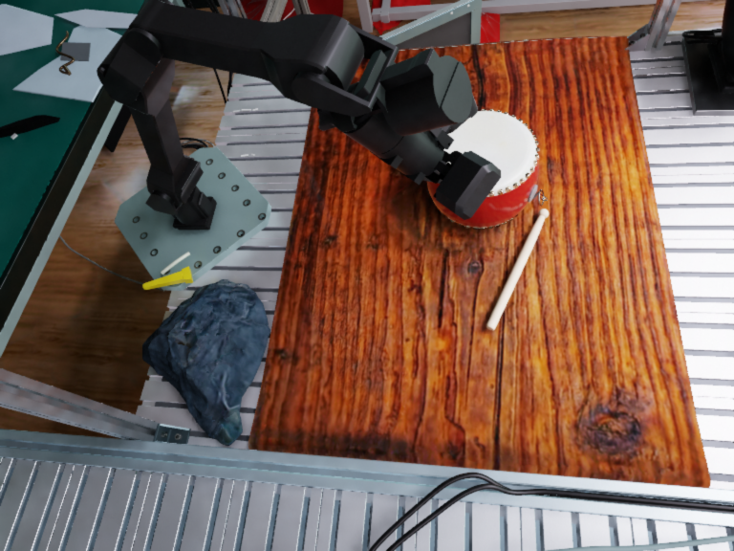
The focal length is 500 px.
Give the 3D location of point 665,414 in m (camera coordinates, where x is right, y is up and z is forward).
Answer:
(0.394, -0.183, 0.665)

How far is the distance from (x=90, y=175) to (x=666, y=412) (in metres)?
2.176

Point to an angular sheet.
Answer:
[88,18]

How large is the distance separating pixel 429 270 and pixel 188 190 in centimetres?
40.6

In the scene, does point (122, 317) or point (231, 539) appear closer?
point (231, 539)

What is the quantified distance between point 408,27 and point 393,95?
2.842ft

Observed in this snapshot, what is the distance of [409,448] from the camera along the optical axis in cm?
69.8

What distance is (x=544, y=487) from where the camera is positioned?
23.57 inches

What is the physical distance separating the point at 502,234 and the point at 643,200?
23.0 centimetres

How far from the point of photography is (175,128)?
0.697 m

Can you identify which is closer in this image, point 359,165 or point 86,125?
point 359,165

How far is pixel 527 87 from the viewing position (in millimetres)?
952

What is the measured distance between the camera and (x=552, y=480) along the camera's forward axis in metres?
0.591

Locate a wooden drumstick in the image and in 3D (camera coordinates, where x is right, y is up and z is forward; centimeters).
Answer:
[520,259], at (23.7, 2.4, 78.0)

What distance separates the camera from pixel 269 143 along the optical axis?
1.008m

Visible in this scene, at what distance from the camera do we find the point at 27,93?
1.212 meters

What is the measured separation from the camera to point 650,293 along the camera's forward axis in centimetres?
74.0

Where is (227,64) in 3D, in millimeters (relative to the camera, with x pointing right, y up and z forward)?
(-133, 202, 483)

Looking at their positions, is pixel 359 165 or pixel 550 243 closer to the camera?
pixel 550 243
